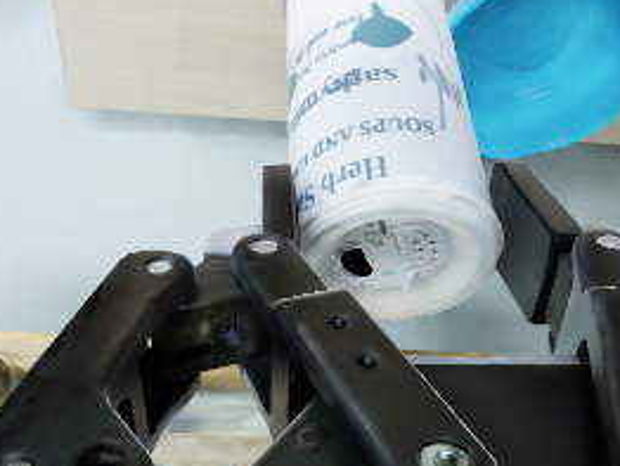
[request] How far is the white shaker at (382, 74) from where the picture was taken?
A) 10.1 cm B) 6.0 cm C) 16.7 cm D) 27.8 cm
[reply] C
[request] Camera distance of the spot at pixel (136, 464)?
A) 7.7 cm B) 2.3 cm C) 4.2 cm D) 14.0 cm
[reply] A
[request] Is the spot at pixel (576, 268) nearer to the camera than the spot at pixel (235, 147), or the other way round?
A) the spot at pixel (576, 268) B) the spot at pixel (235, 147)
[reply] A
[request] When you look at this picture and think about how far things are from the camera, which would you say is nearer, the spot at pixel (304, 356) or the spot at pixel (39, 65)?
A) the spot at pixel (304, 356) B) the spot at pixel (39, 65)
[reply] A
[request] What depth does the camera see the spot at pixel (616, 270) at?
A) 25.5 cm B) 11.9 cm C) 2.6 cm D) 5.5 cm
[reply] B
